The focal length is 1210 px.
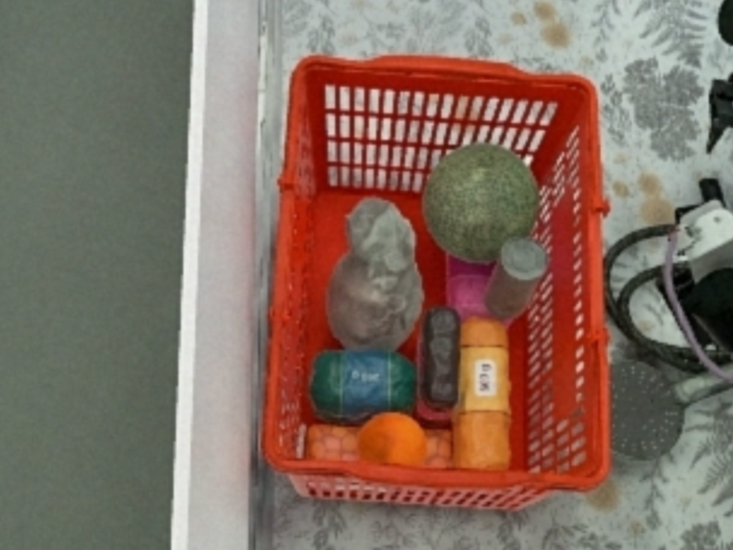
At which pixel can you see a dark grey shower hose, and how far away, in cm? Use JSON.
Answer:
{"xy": [623, 309], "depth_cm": 142.4}

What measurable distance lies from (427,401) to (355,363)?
8.9cm

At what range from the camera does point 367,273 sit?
49.16 inches

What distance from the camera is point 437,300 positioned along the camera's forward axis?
1.434m

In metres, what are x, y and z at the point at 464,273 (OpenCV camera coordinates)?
(0.111, -0.001, 1.381)

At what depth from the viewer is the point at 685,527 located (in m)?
1.352

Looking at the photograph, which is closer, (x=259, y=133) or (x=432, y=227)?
(x=432, y=227)

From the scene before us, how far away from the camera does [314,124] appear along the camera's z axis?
1.362 m

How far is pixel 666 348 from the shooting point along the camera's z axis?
1420 mm

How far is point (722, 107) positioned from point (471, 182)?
0.299 meters

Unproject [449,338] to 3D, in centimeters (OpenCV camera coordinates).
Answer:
(8.9, 6.9, 130.2)

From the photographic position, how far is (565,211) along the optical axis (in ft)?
4.317

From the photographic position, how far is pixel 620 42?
1.614 meters

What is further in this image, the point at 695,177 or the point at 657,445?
the point at 695,177

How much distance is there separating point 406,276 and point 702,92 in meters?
0.562

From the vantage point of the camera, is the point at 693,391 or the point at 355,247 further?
the point at 693,391

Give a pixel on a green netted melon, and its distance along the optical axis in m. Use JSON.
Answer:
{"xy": [483, 206], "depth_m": 1.281}

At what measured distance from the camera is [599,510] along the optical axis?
4.437 ft

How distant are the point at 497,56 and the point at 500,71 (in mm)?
315

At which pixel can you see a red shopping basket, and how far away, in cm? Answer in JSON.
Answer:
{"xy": [432, 75], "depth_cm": 128.9}
